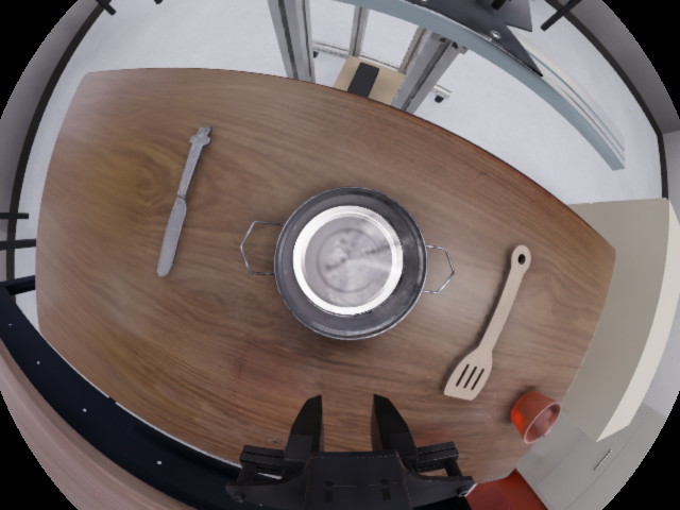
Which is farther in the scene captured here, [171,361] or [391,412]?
[171,361]

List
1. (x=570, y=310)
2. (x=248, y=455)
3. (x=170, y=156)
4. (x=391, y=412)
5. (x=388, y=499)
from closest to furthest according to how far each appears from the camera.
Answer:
(x=388, y=499), (x=248, y=455), (x=391, y=412), (x=170, y=156), (x=570, y=310)

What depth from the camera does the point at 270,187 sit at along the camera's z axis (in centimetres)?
18.0

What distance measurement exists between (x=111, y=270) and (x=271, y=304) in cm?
17.7

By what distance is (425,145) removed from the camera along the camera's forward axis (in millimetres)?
182

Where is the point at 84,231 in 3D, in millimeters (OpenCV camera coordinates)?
(-277, -26, 172)

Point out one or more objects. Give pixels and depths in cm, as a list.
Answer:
- slotted wooden utensil (470,370): 19.1 cm
- silver knife (176,213): 17.5 cm
- orange-red cup (538,410): 17.0 cm
- silver pot (361,268): 18.6 cm

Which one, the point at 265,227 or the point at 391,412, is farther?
the point at 265,227

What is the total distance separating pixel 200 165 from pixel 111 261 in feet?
0.453

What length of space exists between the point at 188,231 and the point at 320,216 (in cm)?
10.9

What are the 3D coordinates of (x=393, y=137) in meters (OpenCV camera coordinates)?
(0.042, -0.092, 0.180)

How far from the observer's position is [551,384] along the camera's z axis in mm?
213

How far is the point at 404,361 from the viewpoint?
196mm

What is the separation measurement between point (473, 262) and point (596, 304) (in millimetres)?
239

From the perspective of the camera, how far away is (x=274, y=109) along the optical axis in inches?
6.84

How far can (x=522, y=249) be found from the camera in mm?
185

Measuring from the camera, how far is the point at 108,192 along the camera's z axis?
0.560 ft

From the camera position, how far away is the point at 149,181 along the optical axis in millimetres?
173
